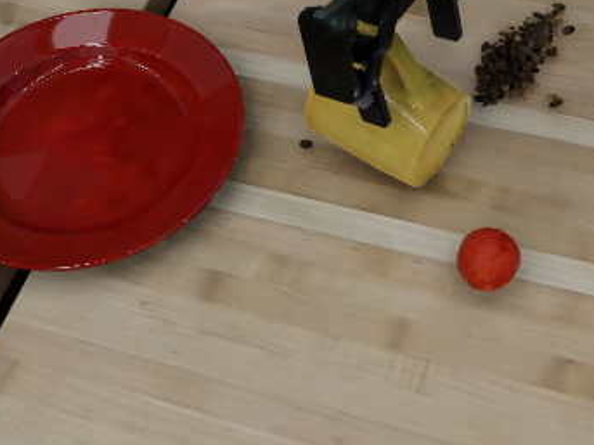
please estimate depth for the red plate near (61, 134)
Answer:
0.708m
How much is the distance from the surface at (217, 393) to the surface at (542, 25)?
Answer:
0.421m
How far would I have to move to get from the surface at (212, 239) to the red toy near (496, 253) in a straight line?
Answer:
0.214m
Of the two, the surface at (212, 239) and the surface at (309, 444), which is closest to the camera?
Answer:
The surface at (309, 444)
